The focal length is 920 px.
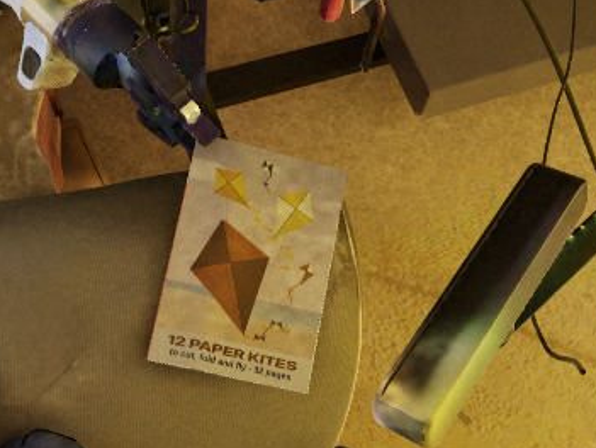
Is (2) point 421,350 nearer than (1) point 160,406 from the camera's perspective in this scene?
Yes

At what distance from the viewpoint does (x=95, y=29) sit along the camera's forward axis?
90.1 centimetres

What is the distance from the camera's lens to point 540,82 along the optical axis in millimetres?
1719

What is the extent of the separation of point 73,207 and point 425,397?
0.556 meters

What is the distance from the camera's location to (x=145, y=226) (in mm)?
892

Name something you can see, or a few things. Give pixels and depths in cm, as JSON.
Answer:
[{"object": "book", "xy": [235, 253], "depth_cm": 87.9}]

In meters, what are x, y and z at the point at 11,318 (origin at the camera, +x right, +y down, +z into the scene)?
(-0.258, 0.085, 0.833)

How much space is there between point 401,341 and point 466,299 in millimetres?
1176

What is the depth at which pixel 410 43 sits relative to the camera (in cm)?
163.3

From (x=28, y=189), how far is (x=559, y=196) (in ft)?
2.319

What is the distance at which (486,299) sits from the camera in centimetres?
46.2

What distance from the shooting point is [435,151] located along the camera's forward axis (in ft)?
5.891

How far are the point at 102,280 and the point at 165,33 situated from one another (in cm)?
31.7

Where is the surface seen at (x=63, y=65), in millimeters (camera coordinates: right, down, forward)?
(-240, -162, 966)

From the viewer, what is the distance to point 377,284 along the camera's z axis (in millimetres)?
1666

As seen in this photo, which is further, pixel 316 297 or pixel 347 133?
pixel 347 133

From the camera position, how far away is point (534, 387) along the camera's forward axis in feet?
5.299

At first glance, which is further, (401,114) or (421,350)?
(401,114)
